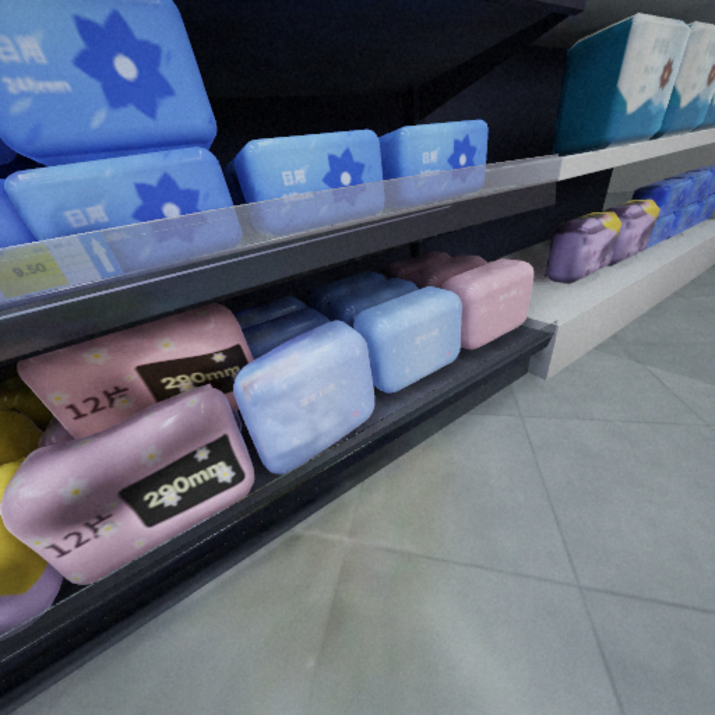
Q: Need depth of the blue pack located at [338, 165] from the camera. Answer in a sentence.
A: From the lens, the blue pack located at [338, 165] is about 32.7 centimeters away.
Q: Report the depth value at the spot at pixel [187, 208]. Answer in a sentence.
A: The image puts the spot at pixel [187, 208] at a depth of 27.0 centimeters.
Q: How far does the camera sit from the spot at pixel [211, 414]? Answer in a sentence.
A: The z-distance from the camera to the spot at pixel [211, 414] is 30.0 centimeters.
Q: The spot at pixel [70, 437] or the spot at pixel [665, 205], farther from camera? Answer in a sentence.
A: Of the spot at pixel [70, 437] and the spot at pixel [665, 205], the camera is farther from the spot at pixel [665, 205].
Q: The spot at pixel [84, 31] is how far from the camera? Answer in a sentence.
A: Relative to the camera, the spot at pixel [84, 31] sits at a depth of 20.7 centimeters.
Q: Judge whether the spot at pixel [648, 285] lies more than 160 centimeters away from the camera. Yes or no?
A: no
Q: Quick check: how far is the blue pack located at [338, 165] from the spot at pixel [665, 205]? Answer in a sentence.
A: The blue pack located at [338, 165] and the spot at pixel [665, 205] sit about 107.3 centimeters from each other.
